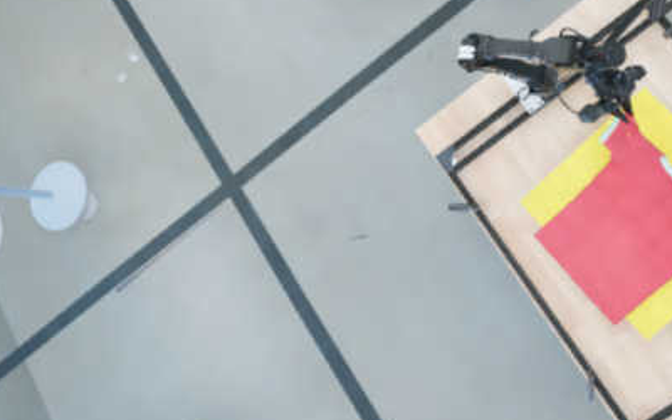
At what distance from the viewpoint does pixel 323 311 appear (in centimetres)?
289.0

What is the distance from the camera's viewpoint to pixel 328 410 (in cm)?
285.5

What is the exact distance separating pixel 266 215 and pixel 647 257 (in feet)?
5.926

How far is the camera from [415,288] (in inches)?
107.34

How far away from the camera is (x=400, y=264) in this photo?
275.9 cm

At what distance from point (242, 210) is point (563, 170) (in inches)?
67.71

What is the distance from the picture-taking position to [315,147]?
2.953 m

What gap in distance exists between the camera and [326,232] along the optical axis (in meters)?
2.905

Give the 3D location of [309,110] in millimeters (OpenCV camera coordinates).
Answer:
(-114, -455, 2974)

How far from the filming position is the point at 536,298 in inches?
70.35

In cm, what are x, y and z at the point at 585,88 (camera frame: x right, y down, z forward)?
(71.2, -34.8, 177.6)

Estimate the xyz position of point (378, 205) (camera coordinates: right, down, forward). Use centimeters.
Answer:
(18.7, -2.0, 281.3)

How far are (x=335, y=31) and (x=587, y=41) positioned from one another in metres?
1.705

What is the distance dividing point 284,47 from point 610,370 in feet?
6.670

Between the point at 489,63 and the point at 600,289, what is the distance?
66.0cm

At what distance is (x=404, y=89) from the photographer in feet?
9.171

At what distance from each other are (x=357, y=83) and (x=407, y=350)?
117.0 cm

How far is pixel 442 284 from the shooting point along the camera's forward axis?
105.52 inches
